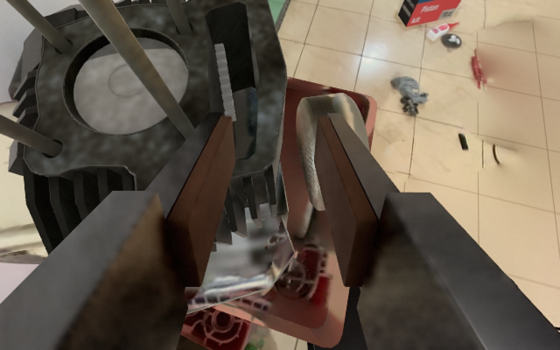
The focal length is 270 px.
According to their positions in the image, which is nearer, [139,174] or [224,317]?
[139,174]

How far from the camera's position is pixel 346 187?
0.156 ft

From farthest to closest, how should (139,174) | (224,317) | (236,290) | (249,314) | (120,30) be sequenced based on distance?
1. (224,317)
2. (249,314)
3. (236,290)
4. (139,174)
5. (120,30)

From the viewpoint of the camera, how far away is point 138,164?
0.366 feet

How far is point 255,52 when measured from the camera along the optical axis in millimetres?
127

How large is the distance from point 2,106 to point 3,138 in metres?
0.058

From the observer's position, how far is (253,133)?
0.686 ft

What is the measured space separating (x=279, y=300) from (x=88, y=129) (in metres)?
0.206

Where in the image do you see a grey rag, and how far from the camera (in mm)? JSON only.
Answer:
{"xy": [403, 91], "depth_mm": 1276}

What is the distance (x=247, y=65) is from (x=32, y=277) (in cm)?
17.6

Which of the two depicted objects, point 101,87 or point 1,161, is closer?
point 101,87

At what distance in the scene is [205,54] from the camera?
0.415 ft

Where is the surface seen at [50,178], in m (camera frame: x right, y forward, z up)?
(-0.094, 0.112, -0.002)

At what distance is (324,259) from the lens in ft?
0.868

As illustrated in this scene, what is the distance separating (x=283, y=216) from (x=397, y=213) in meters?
0.161

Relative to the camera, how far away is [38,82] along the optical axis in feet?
0.397

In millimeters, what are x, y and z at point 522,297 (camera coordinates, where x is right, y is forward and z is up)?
(21, 23, -10)

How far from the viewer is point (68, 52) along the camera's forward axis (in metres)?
0.125
